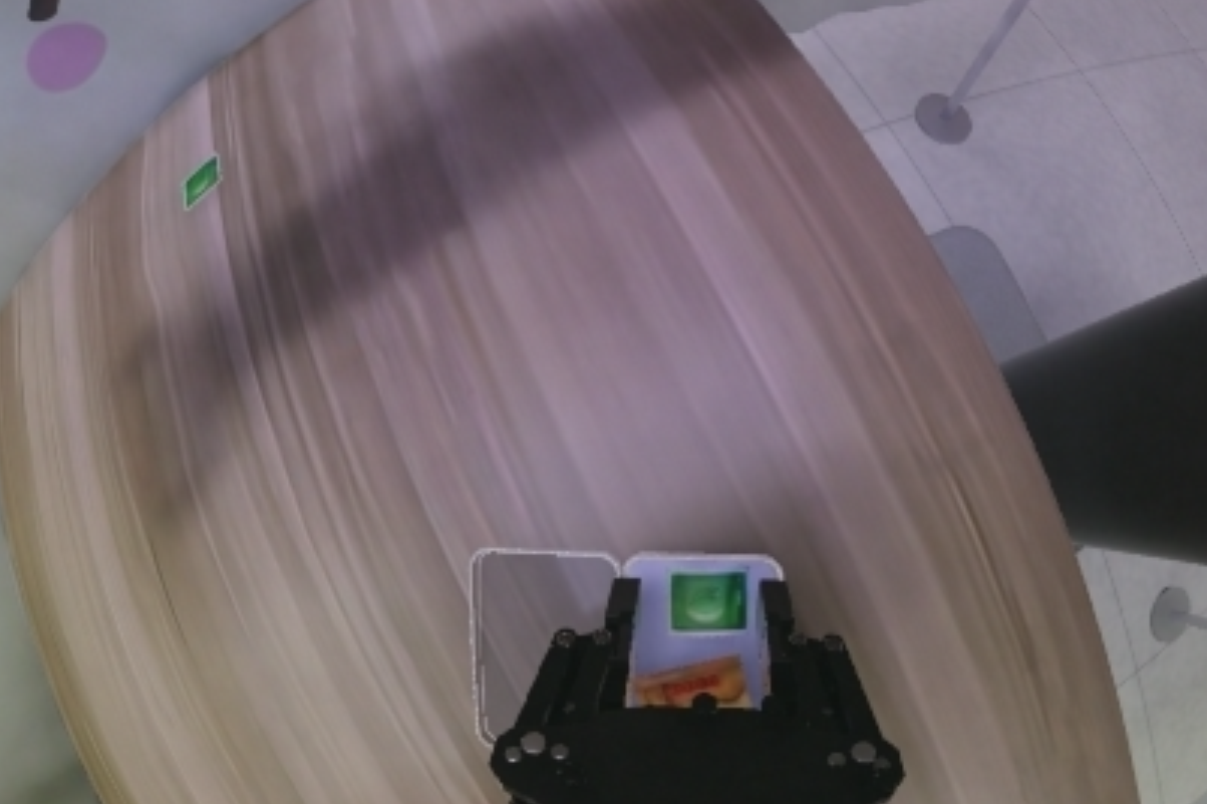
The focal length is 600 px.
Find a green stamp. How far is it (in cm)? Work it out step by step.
Location: (690, 612)
Opposite edges: (668, 600), (749, 600)
Size in the image = 749 - 668 = 81 px
Real size ≈ 2.9 cm
Depth = focal length · real size / size in the image = 600 · 2.9 / 81 = 21.5 cm
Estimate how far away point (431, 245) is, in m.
0.224
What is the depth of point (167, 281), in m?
0.227
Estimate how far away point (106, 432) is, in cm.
22.6
